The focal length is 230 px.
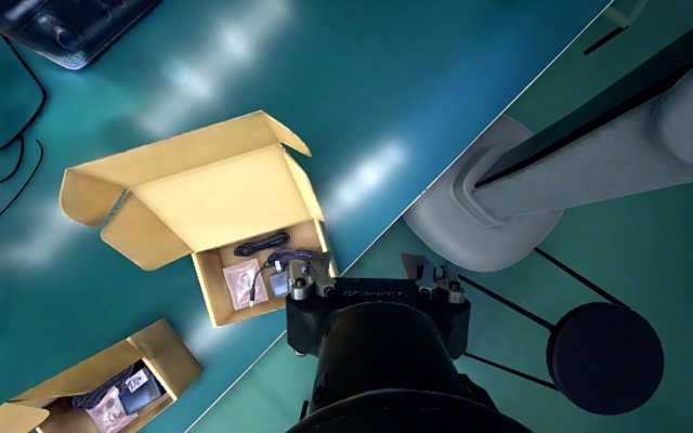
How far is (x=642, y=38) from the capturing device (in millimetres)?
1079

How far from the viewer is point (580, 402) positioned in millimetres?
608

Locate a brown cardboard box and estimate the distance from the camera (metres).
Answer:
(186, 212), 0.251 metres

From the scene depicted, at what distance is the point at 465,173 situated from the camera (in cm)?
77.0

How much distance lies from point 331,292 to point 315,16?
412mm

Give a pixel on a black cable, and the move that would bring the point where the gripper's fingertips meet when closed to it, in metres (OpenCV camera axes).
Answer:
(262, 245), offset (-0.140, 0.005, 0.096)

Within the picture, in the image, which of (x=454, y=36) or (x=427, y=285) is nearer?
(x=427, y=285)

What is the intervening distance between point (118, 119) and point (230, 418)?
4.411 ft

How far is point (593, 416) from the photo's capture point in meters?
1.08

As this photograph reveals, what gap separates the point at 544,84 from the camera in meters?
1.08

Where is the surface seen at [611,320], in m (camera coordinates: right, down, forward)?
(0.705, 0.278, 0.608)

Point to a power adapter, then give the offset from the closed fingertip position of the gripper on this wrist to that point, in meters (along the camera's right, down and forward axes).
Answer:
[280, 274], offset (-0.110, 0.044, 0.084)

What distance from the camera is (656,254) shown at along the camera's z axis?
1.08m

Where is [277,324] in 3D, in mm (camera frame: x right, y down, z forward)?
(-103, 162, 344)

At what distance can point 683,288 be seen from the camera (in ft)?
3.53

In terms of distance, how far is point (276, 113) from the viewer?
13.57 inches

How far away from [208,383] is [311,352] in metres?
0.36

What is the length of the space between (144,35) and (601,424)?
2091 mm

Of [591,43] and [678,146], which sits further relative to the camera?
[591,43]

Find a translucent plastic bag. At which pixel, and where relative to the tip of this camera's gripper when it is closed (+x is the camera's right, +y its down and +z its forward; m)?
(238,278), offset (-0.172, 0.052, 0.092)

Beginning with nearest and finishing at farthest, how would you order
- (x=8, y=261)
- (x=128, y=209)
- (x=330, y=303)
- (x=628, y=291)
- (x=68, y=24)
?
(x=330, y=303)
(x=128, y=209)
(x=68, y=24)
(x=8, y=261)
(x=628, y=291)

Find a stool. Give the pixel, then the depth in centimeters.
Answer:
[601, 369], 60.8 centimeters
